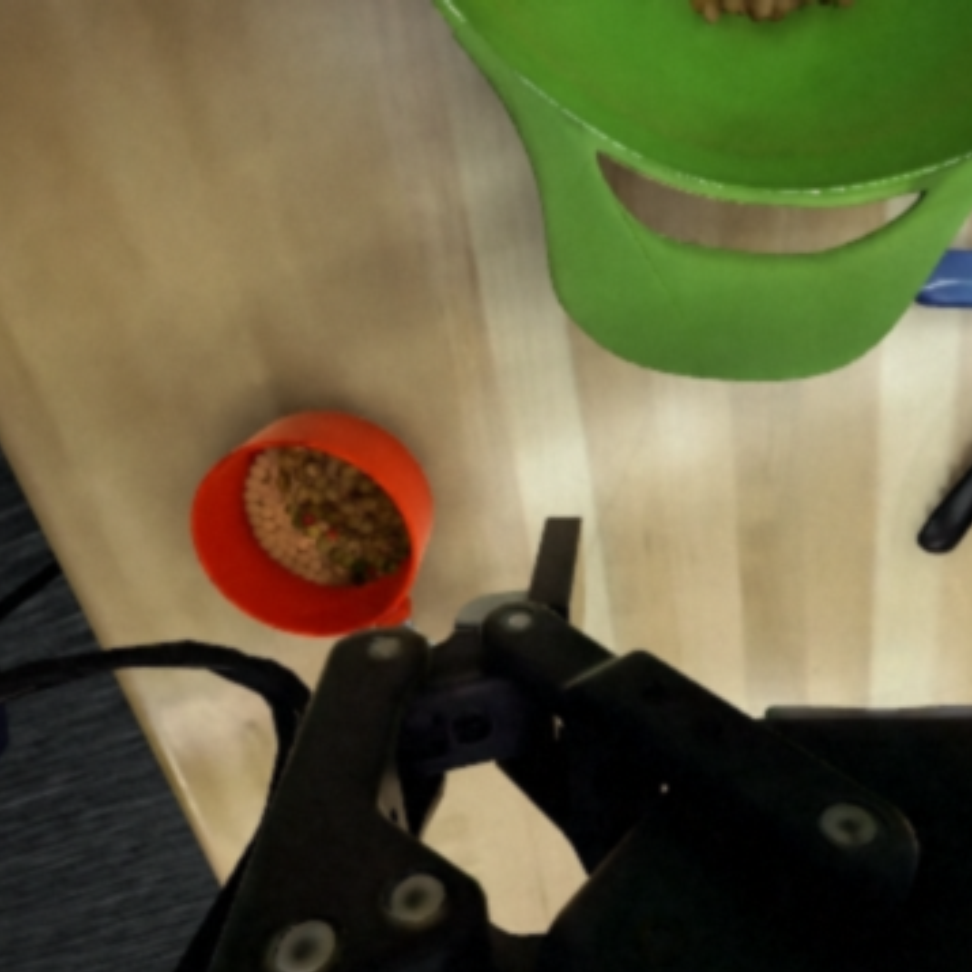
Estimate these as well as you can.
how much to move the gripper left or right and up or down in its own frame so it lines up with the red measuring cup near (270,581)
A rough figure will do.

Left 16 centimeters, down 6 centimeters.

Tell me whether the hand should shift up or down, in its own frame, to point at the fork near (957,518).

Down.

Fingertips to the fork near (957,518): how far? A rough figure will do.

15 centimeters.

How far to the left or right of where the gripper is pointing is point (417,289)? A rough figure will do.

Left 10 centimeters.

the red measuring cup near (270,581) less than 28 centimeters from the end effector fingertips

Yes.

